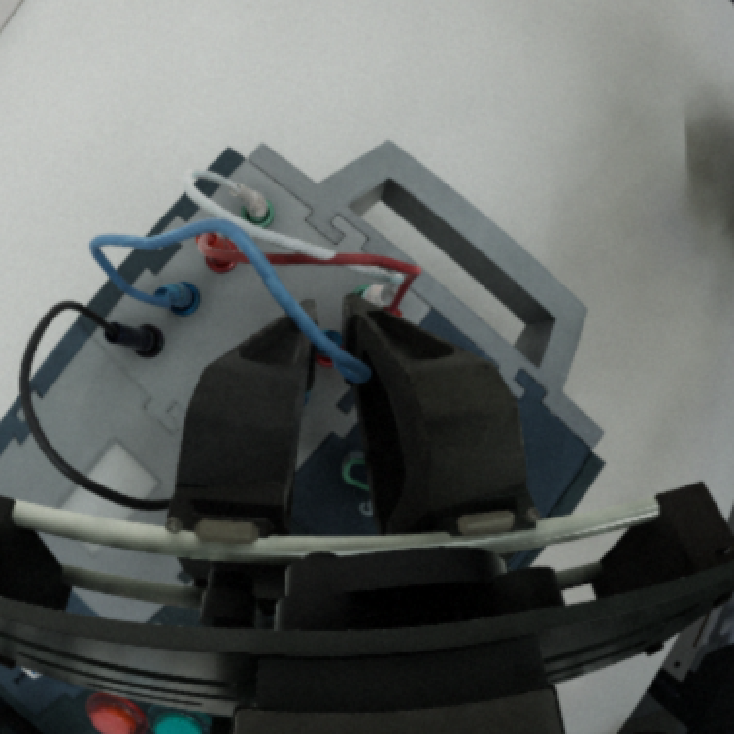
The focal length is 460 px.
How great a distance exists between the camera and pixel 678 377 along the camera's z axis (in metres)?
0.300

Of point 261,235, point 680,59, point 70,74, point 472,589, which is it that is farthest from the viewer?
point 680,59

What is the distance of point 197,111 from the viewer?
25.4 cm

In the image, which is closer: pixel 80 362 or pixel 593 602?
pixel 593 602

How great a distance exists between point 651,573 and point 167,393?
0.549ft

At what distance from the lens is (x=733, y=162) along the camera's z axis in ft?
1.034

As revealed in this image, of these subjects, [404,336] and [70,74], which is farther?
[70,74]

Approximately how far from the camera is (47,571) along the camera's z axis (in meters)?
0.073

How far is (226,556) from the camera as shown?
0.221 ft

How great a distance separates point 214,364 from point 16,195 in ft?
0.924

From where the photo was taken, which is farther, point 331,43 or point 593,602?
point 331,43

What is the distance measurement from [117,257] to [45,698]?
26.6 cm

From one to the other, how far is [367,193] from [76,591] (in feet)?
0.719

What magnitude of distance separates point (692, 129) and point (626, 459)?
0.937 ft

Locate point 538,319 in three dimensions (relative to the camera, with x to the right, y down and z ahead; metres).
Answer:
(0.079, -0.019, 0.204)

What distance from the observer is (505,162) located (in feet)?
0.922

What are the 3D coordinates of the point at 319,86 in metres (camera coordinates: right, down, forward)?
(-0.027, -0.183, 0.265)

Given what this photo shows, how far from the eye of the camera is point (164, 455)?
0.558 ft

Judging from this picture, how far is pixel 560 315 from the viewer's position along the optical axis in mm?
191

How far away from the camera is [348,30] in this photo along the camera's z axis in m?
0.267

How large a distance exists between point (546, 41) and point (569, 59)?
2.3 centimetres

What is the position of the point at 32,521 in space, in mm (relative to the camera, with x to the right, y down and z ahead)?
(-55, 30, 62)

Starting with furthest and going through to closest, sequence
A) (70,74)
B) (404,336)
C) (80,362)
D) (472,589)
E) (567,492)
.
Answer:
(70,74)
(567,492)
(80,362)
(404,336)
(472,589)
